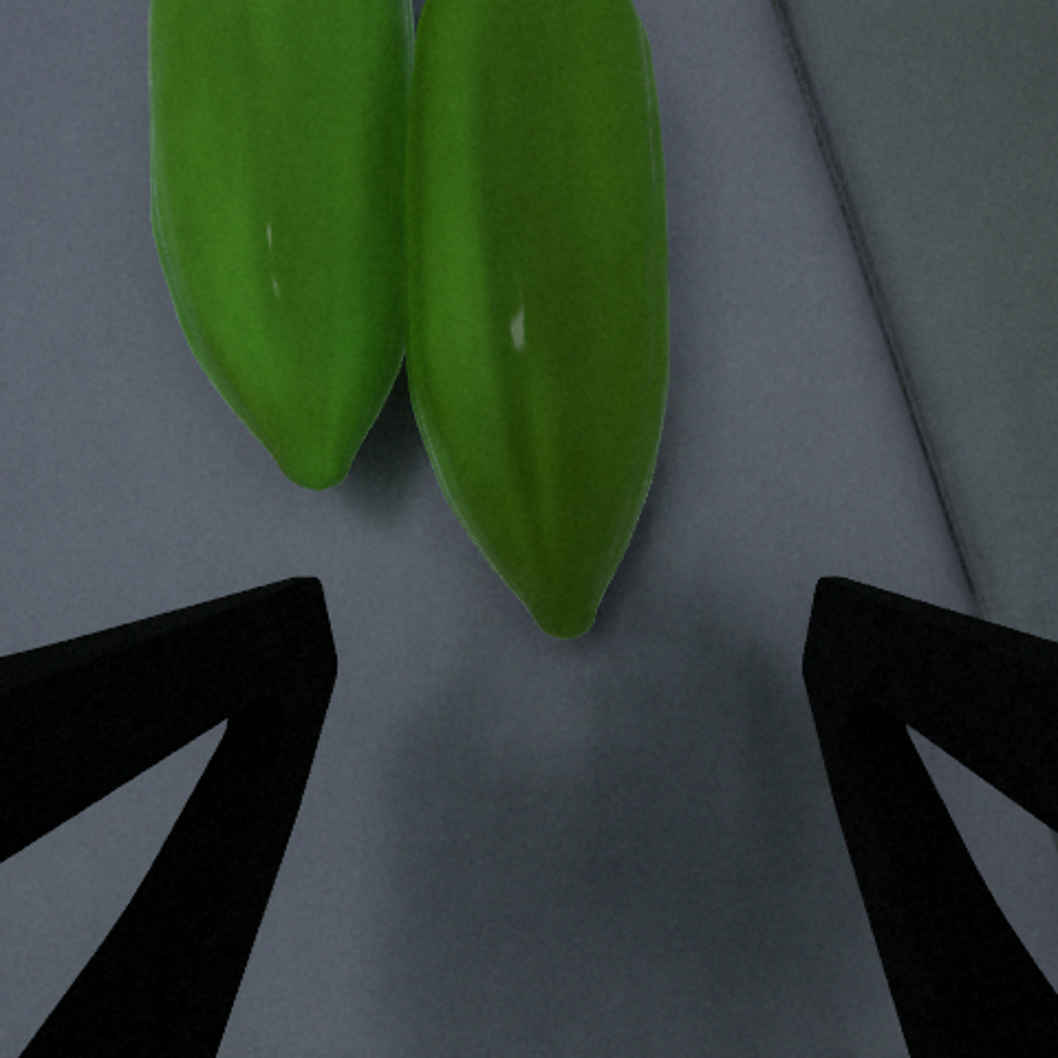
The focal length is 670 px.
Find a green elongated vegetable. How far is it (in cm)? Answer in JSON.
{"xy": [543, 146], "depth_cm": 10.9}
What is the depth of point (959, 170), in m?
0.13
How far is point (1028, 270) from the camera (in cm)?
11.9
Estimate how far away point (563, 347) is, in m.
0.11
